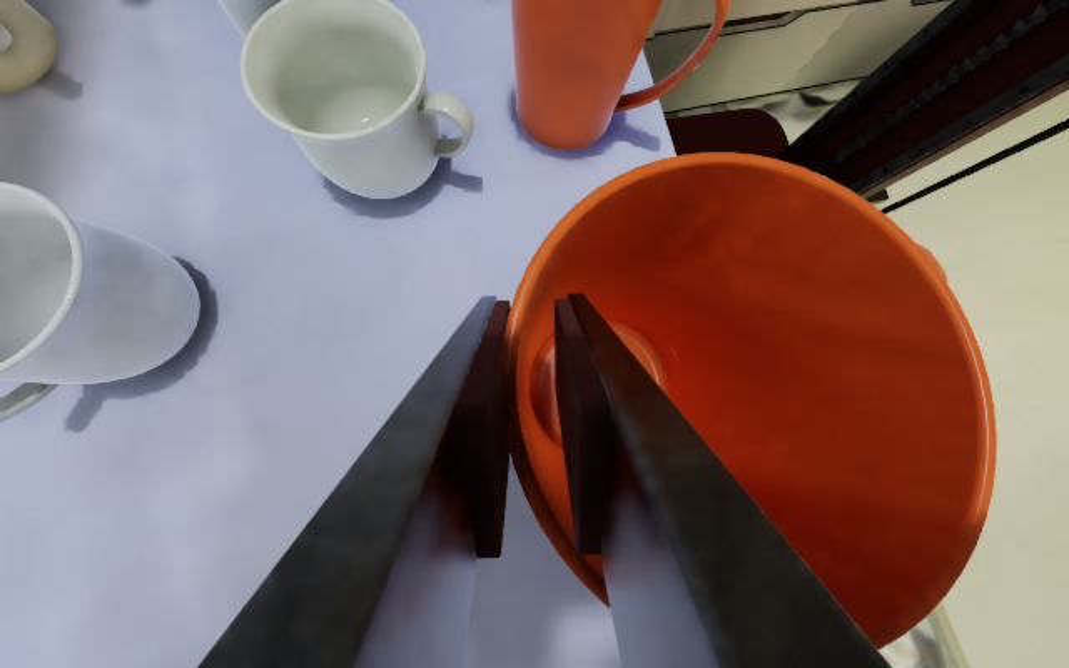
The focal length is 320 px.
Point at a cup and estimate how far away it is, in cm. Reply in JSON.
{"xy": [313, 69], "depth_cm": 18.0}
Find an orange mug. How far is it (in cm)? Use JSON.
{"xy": [552, 102], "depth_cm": 18.9}
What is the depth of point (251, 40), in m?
0.151
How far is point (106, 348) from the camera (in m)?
0.146
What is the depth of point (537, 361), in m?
0.150
